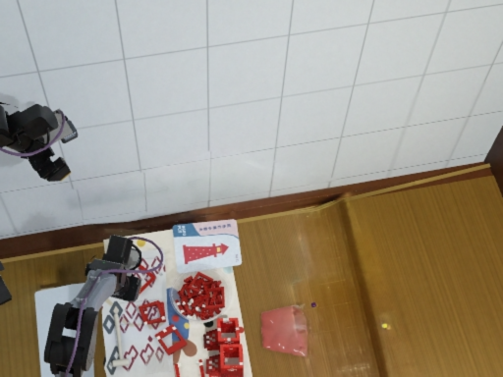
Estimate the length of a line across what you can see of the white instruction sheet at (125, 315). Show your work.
Actual size ≈ 17.7 cm
Edge pixels: (102, 318), (167, 312)
Size in the image = √((167 - 102)² + (318 - 312)²) = 65 px
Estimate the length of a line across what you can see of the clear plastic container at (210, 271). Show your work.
Actual size ≈ 16.6 cm
Edge pixels: (170, 293), (231, 293)
Size in the image = 231 - 170 = 61 px
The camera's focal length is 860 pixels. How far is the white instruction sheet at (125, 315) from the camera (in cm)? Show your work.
Depth = focal length × actual size / size in the image = 860 × 17.7 / 65 = 234.2 cm
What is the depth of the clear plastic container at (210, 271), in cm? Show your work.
Depth = focal length × actual size / size in the image = 860 × 16.6 / 61 = 234.0 cm
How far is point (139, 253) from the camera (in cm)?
209.2
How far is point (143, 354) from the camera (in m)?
2.294
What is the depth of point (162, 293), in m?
2.382
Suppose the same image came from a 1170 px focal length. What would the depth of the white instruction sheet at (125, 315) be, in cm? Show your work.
Depth = focal length × actual size / size in the image = 1170 × 17.7 / 65 = 318.6 cm
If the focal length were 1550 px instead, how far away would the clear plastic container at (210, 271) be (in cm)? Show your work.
Depth = focal length × actual size / size in the image = 1550 × 16.6 / 61 = 421.8 cm
